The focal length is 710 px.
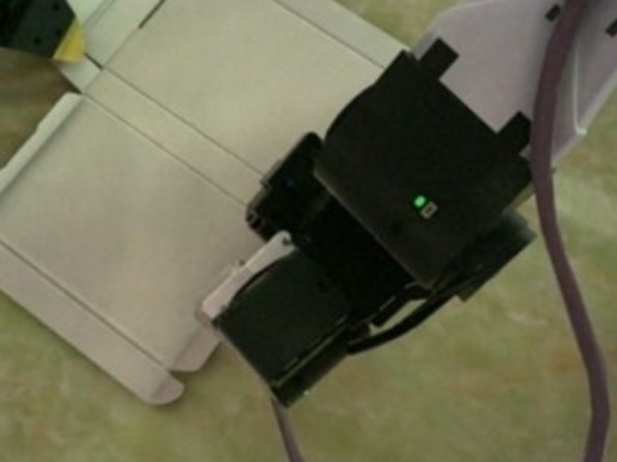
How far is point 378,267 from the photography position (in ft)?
1.017

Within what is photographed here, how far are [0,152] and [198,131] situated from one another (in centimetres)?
15.5

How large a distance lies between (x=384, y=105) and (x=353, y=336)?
115 mm

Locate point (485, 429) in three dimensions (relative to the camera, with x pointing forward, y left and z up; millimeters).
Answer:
(493, -122, -137)

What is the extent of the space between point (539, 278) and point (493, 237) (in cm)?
28.3

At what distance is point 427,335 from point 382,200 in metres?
0.265

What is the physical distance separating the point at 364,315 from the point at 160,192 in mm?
278

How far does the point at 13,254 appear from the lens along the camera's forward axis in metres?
0.521

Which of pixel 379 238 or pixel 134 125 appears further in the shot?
pixel 134 125

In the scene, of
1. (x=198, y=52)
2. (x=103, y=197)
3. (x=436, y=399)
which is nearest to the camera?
(x=436, y=399)

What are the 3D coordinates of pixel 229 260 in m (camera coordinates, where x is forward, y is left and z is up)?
(0.523, 0.058, -0.022)

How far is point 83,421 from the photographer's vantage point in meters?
0.487

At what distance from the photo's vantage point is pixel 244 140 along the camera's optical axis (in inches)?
21.78

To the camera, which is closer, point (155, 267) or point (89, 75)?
point (155, 267)

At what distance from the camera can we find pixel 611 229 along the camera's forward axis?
21.28 inches

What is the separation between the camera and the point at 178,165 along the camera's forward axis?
544 millimetres

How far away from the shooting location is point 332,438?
1.601ft

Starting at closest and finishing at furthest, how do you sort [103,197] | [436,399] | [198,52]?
[436,399] → [103,197] → [198,52]

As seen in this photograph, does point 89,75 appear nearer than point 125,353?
No

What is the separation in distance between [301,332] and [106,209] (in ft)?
0.924

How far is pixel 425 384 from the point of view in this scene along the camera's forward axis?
1.645 ft

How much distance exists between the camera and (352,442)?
48.7 cm

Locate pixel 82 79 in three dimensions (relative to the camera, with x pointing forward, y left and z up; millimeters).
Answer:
(562, 179, 120)
